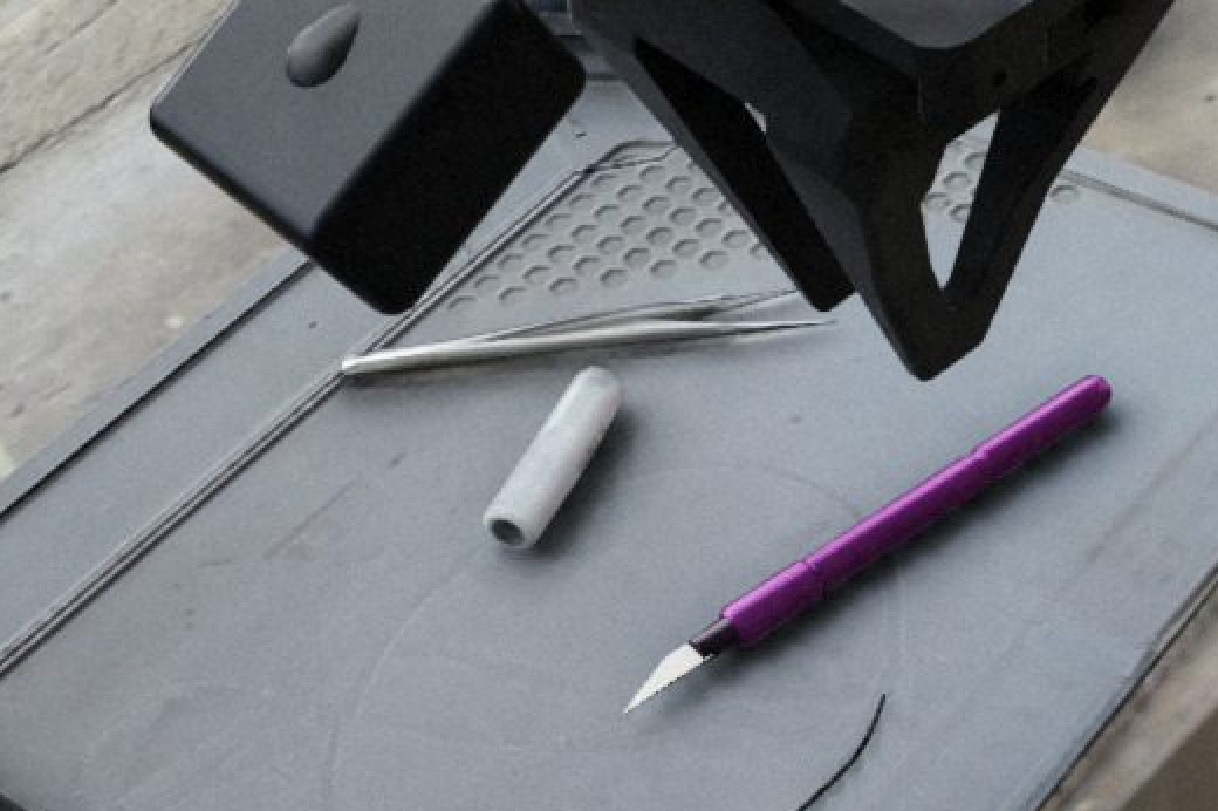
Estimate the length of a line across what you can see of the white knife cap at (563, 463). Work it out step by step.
Real size ≈ 1.1 cm
Edges: (533, 443), (580, 474)
Apparent size = sqrt((580 - 533)^2 + (474 - 443)^2) = 56 px
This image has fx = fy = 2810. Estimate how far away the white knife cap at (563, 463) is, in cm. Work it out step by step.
Depth = focal length * real size / apparent size = 2810 * 1.1 / 56 = 55.2 cm
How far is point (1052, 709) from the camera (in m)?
0.507
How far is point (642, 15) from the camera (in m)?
0.411
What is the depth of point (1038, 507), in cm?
54.2
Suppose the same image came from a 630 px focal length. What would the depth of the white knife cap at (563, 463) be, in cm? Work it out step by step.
Depth = focal length * real size / apparent size = 630 * 1.1 / 56 = 12.4 cm
